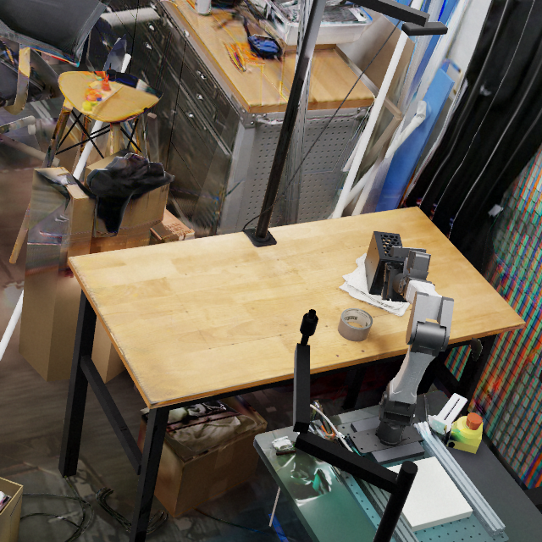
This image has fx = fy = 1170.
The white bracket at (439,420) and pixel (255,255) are 0.8 m apart.
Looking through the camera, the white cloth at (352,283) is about 3.4 m away.
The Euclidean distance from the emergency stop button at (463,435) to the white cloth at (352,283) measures 0.6 m.
